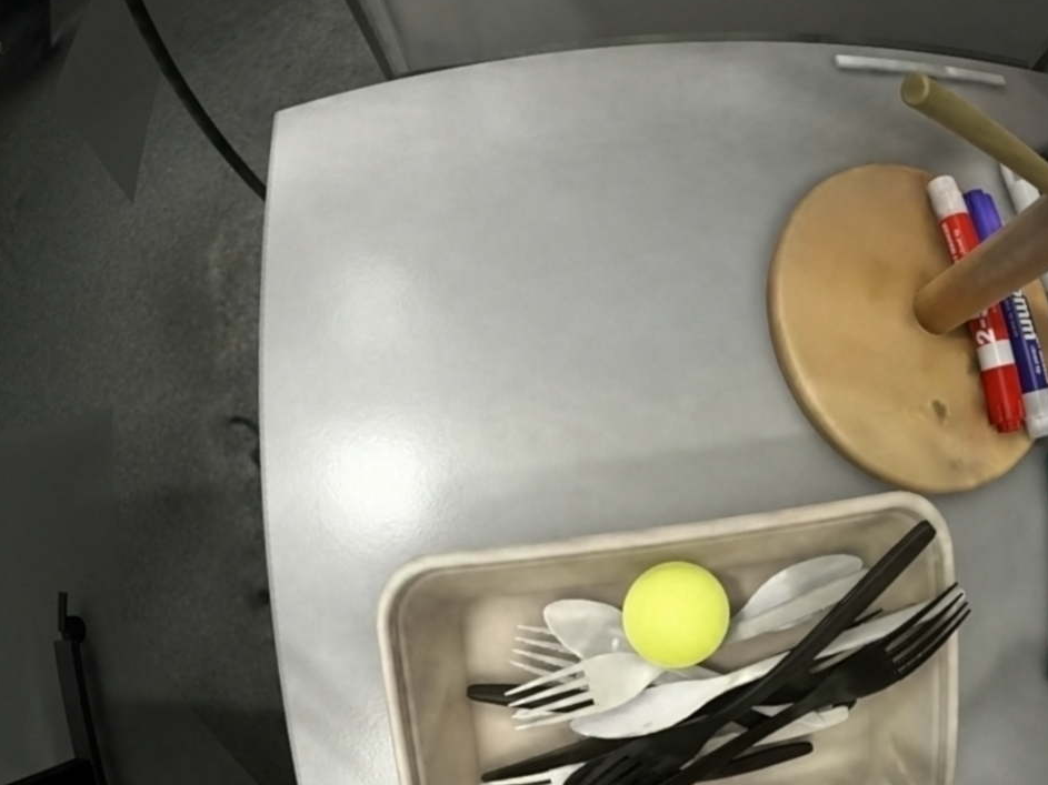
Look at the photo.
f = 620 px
<question>Teleop here, how wide is the yellow ball at (686, 604) so I can set the jaws?</question>
<answer>Roughly 3.8 cm.</answer>
<question>Please tell me the depth of the white plastic fork at (561, 776) as seen from the camera.</question>
<answer>Roughly 23.3 cm.</answer>
<question>The black plastic utensil at (792, 748) is how far from the yellow ball at (686, 604)?</question>
<answer>Roughly 10.2 cm.</answer>
